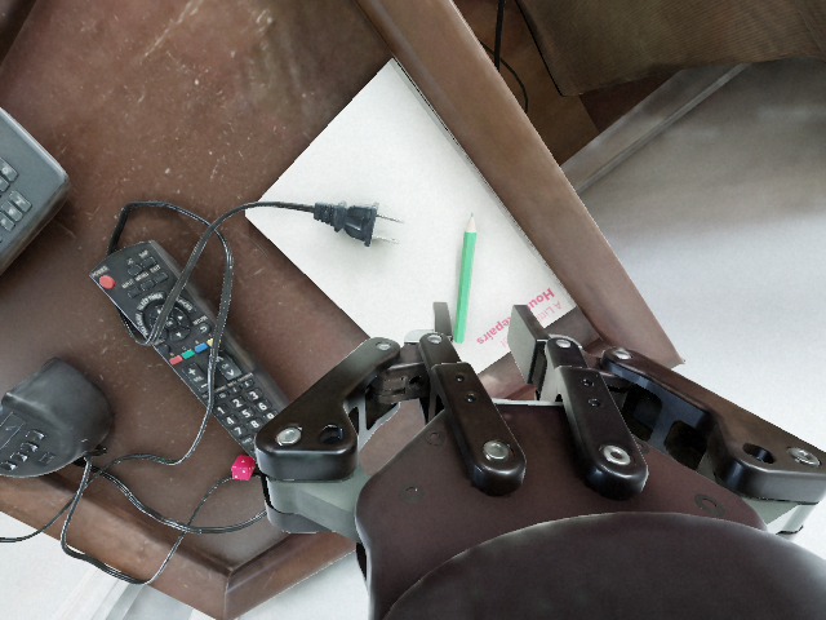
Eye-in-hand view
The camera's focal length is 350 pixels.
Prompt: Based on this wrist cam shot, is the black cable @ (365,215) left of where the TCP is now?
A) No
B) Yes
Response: B

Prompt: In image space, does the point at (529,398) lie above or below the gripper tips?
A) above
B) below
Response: B

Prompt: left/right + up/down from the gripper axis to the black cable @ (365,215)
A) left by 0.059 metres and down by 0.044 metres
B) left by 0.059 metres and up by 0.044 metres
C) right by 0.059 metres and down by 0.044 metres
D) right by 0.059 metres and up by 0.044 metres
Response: B

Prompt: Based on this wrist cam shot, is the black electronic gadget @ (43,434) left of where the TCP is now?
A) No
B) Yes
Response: B

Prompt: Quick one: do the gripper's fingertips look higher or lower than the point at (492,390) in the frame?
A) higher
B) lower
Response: A

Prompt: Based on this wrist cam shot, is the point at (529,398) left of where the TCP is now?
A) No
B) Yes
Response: A

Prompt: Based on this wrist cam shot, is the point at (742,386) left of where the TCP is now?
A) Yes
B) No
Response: B

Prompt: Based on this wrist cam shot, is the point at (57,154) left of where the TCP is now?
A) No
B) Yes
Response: B

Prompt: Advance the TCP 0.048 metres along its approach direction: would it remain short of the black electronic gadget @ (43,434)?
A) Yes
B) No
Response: B

